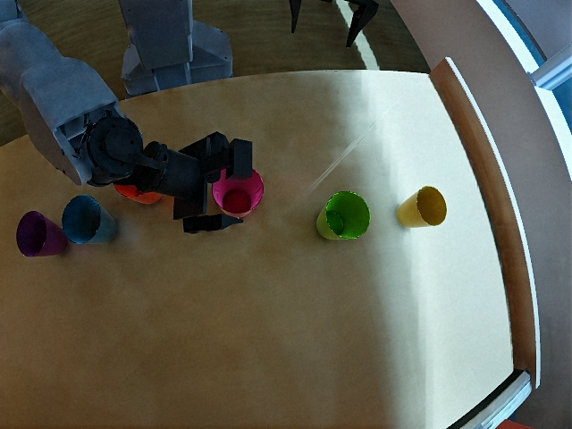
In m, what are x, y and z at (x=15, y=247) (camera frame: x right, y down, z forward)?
(-0.553, 0.067, 0.367)

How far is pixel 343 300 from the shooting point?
1.560 feet

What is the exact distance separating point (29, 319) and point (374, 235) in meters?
0.716

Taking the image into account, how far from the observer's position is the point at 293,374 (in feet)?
1.406

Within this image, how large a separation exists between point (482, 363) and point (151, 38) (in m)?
1.237

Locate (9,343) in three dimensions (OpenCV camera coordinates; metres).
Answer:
(-0.574, 0.268, 0.316)

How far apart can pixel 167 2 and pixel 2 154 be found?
551mm

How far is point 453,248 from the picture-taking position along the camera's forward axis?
549 millimetres

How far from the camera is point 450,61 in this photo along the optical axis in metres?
0.624

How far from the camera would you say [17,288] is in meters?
0.351

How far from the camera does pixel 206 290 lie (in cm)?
43.6

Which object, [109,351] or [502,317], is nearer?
[109,351]

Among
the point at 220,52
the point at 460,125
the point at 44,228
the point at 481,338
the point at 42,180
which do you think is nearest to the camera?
the point at 44,228

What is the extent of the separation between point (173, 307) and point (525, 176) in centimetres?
178.3

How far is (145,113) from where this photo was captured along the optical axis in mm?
483

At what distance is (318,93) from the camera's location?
56.8 centimetres

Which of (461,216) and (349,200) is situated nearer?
(349,200)
